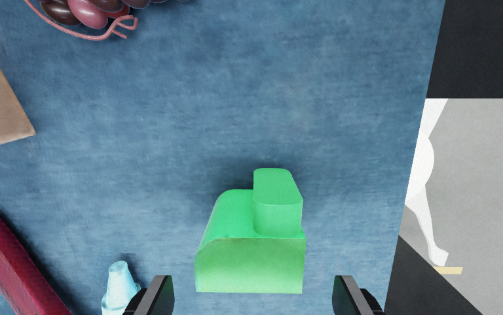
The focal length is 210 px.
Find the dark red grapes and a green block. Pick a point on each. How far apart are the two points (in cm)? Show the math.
Dark red grapes: pixel (93, 14), depth ≈ 12.1 cm
Green block: pixel (274, 237), depth ≈ 11.1 cm
Difference across the image ≈ 16.4 cm
Depth difference = 12.1 - 11.1 = 1.0 cm
Total distance = √(difference across the image² + depth difference²) = √(16.4² + 1.0²) = 16.4 cm
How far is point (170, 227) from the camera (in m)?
0.182
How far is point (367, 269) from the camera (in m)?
0.191
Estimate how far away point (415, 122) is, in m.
0.154
